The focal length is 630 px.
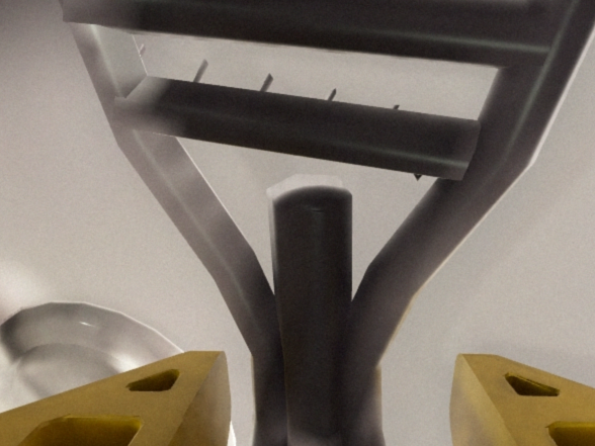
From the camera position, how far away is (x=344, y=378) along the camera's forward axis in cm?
8.1

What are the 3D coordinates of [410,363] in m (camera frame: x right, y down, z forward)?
(0.018, 0.022, 0.099)

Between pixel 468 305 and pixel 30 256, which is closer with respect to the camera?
pixel 468 305

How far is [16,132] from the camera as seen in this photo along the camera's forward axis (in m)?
0.100

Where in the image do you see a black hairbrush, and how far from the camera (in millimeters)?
[328,370], 80 millimeters

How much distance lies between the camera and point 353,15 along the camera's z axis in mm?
57

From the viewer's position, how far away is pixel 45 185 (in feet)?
0.339

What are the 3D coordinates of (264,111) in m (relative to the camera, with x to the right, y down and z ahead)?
(-0.003, -0.012, 0.065)

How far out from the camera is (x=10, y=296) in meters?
0.118

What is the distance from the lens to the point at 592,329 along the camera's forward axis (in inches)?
3.41

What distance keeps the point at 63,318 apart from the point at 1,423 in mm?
43

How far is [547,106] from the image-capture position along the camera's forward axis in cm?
5.6

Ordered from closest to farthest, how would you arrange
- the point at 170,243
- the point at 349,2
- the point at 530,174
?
the point at 349,2, the point at 530,174, the point at 170,243

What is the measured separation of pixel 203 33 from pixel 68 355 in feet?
0.246

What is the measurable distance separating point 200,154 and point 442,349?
4.6cm

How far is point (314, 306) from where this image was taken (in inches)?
2.93

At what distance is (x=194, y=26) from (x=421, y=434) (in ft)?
0.248

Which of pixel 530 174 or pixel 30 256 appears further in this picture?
pixel 30 256
